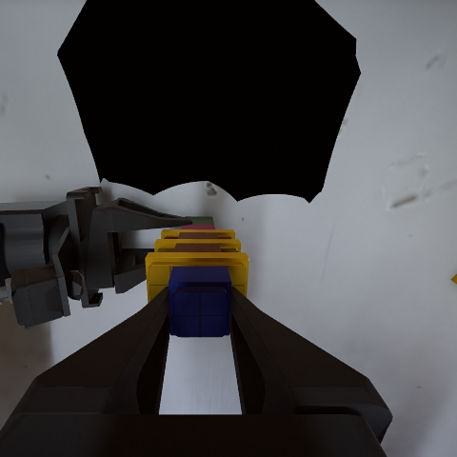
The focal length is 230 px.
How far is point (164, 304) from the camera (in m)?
0.099
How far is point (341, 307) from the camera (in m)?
0.292
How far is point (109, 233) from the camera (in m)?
0.195
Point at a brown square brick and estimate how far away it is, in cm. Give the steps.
Location: (208, 248)
Edges: (174, 247), (219, 247)
Apparent size = 219 - 174 = 45 px
Actual size ≈ 3.1 cm
Depth = focal length × actual size / apparent size = 230 × 3.1 / 45 = 15.8 cm
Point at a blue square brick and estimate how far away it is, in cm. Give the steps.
Location: (202, 299)
Edges: (200, 265), (200, 337)
Apparent size = 337 - 265 = 72 px
Actual size ≈ 3.7 cm
Depth = focal length × actual size / apparent size = 230 × 3.7 / 72 = 11.8 cm
